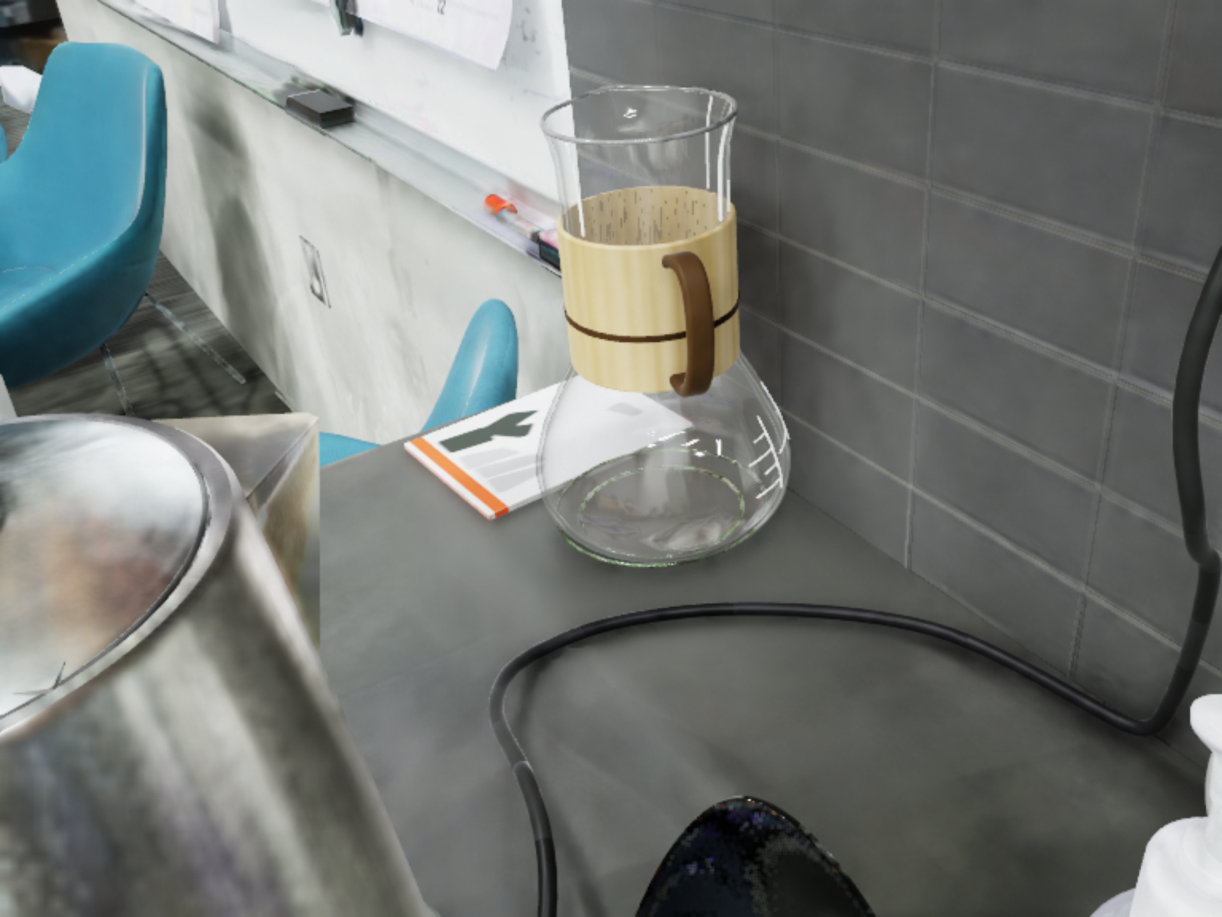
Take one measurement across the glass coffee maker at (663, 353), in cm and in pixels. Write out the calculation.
True size ≈ 22.8 cm
Opposite edges: (663, 85), (663, 566)
Apparent size = 566 − 85 = 481 px
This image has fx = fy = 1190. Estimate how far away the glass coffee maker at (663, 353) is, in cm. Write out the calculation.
Distance from the camera = focal length × true size ÷ apparent size = 1190 × 22.8 ÷ 481 = 56.4 cm
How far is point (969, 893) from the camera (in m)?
0.416
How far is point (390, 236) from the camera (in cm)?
166.0
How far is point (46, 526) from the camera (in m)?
0.215
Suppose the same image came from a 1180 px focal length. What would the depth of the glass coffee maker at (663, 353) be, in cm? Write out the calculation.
Distance from the camera = focal length × true size ÷ apparent size = 1180 × 22.8 ÷ 481 = 55.9 cm
